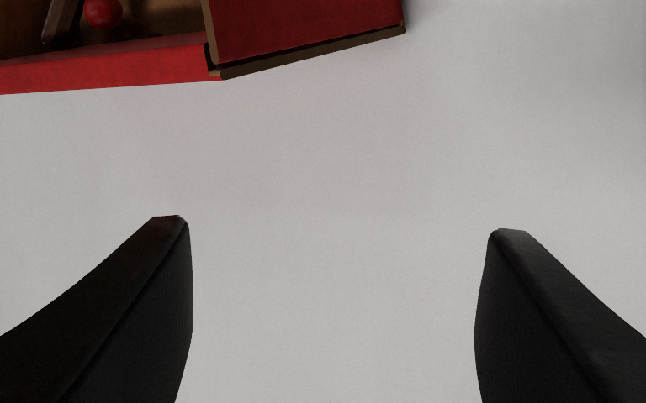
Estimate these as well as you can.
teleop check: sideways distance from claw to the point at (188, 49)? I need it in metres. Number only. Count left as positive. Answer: +0.034
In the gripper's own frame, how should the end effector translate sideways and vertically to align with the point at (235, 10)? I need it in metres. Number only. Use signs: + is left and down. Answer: +0.023, -0.020
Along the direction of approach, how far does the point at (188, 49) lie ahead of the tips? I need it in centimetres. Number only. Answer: 6.9
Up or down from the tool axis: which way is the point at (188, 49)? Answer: up
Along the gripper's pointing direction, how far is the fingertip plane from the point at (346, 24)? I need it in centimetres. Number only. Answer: 10.1
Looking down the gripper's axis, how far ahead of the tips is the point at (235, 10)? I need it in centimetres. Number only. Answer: 7.2
